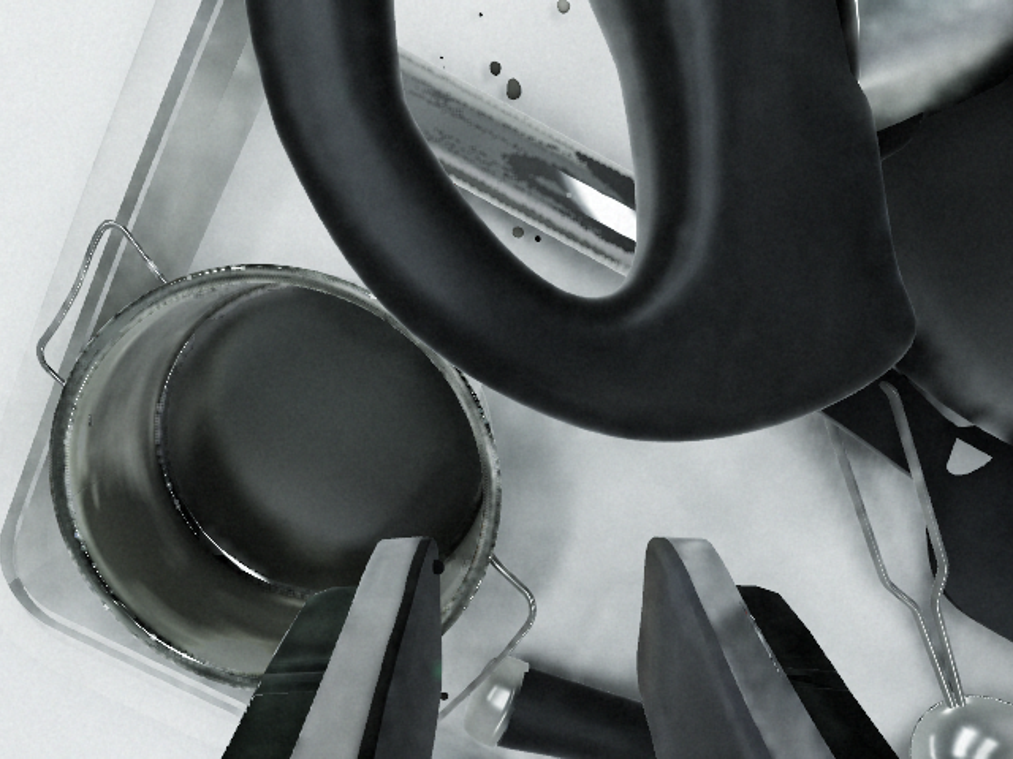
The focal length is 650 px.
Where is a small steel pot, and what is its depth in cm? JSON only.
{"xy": [249, 475], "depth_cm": 17.6}
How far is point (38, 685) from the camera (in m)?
0.196
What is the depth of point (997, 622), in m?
0.168
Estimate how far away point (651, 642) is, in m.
0.073
